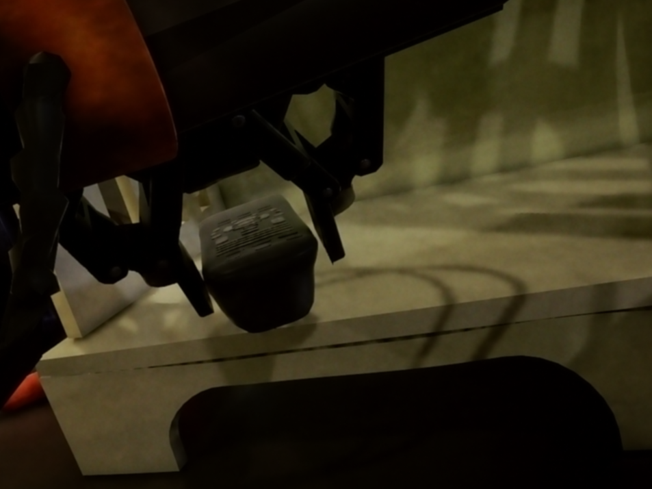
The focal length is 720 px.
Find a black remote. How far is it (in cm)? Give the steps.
Pixel: (248, 265)
Endpoints: (205, 284), (318, 246)
Apparent size = sqrt((318 - 205)^2 + (284 - 246)^2) = 119 px
True size ≈ 4.9 cm
Distance = focal length * true size / apparent size = 720 * 4.9 / 119 = 29.6 cm
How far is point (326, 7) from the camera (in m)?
0.144
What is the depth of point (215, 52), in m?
0.143
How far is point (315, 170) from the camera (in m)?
0.283
